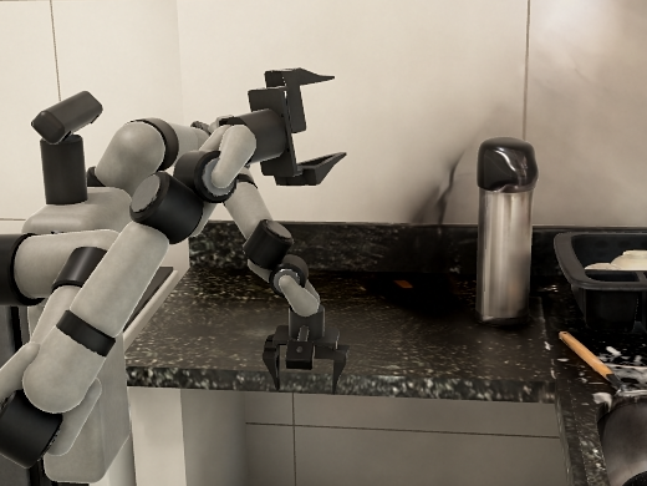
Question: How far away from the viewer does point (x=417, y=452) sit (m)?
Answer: approx. 2.65 m

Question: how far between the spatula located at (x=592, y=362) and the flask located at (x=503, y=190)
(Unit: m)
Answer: approx. 0.36 m

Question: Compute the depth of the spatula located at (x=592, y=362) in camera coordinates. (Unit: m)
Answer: approx. 1.96 m

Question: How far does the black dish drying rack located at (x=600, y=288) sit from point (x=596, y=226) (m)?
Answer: approx. 0.39 m

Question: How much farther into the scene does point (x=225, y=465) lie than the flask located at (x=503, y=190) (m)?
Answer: approx. 0.39 m

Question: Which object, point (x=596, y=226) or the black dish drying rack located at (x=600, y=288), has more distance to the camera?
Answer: point (x=596, y=226)

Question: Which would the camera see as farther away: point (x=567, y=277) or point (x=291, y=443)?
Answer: point (x=291, y=443)

